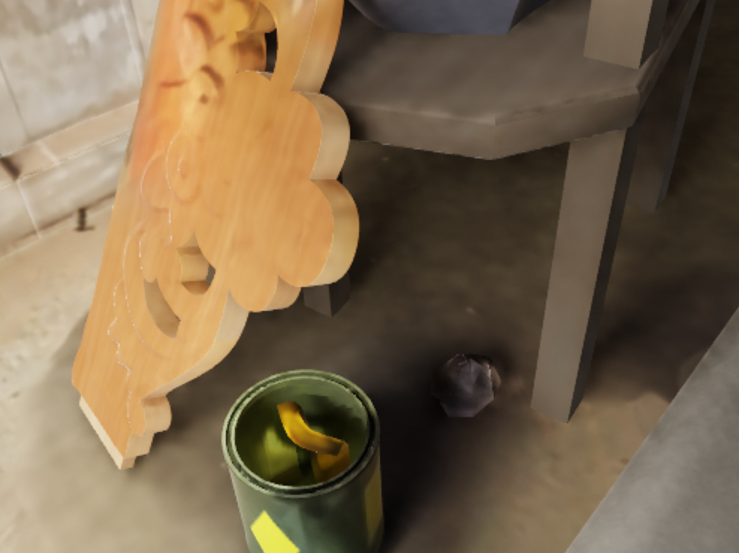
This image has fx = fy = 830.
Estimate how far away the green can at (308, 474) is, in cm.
58.3
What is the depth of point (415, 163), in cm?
102.4
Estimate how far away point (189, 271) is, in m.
0.60
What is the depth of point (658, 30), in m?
0.49
